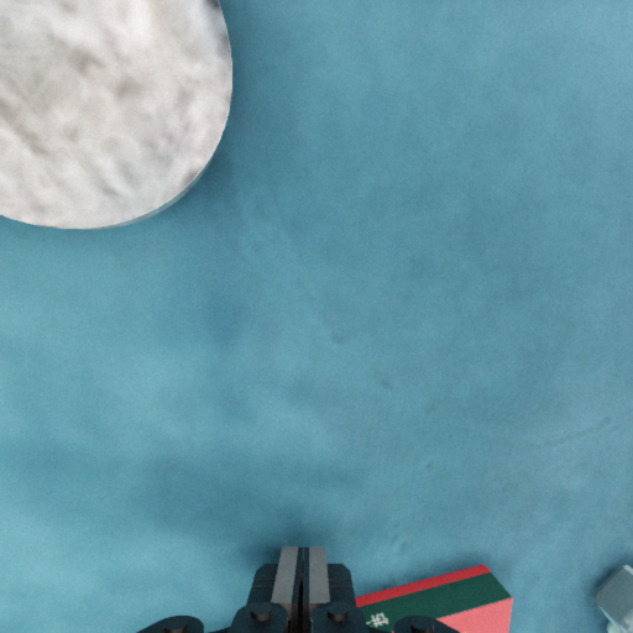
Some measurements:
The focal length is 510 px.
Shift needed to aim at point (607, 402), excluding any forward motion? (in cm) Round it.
Translate 11 centimetres right and 5 centimetres up.
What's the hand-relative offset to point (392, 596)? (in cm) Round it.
Head 3 centimetres right, 1 centimetre down and 2 centimetres forward.
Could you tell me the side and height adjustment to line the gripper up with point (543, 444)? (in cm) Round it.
9 centimetres right and 4 centimetres up.
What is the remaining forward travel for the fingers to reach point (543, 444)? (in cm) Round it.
3 centimetres from the fingertips.
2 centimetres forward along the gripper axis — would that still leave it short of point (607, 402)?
Yes
